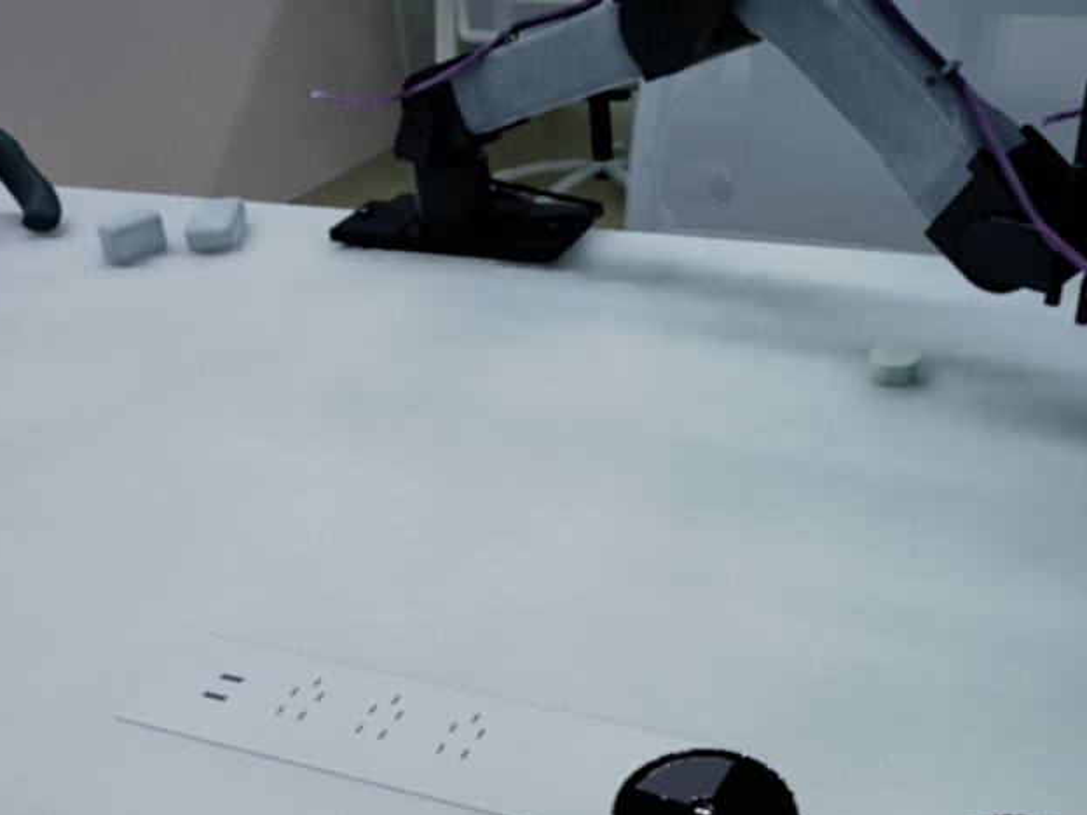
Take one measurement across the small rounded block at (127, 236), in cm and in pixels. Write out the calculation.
True size ≈ 5.3 cm
Edge pixels: (101, 245), (161, 225)
Size in pixels = sqrt((161 - 101)^2 + (245 - 225)^2) = 63 px
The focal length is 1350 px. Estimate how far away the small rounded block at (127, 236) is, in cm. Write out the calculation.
Distance = focal length * true size / size in pixels = 1350 * 5.3 / 63 = 113.6 cm
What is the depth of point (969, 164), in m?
0.740
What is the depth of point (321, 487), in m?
0.804
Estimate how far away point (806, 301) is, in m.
0.979
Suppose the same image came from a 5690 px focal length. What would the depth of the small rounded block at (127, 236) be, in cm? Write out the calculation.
Distance = focal length * true size / size in pixels = 5690 * 5.3 / 63 = 478.7 cm
